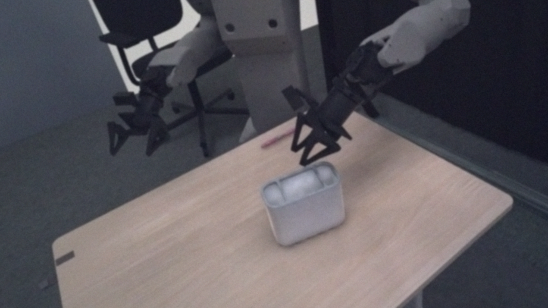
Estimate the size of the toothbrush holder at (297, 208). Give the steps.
Real size ≈ 14.5 cm
Edges: (268, 217), (341, 189)
Size in the image = √((341 - 268)² + (217 - 189)²) = 78 px
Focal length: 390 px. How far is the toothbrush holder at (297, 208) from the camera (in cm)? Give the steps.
Distance = focal length · real size / size in the image = 390 · 14.5 / 78 = 72.5 cm
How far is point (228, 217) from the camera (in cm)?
85.8
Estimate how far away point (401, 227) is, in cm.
76.7
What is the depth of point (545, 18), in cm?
145.0
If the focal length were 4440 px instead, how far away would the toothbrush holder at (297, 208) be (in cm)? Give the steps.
Distance = focal length · real size / size in the image = 4440 · 14.5 / 78 = 825.4 cm
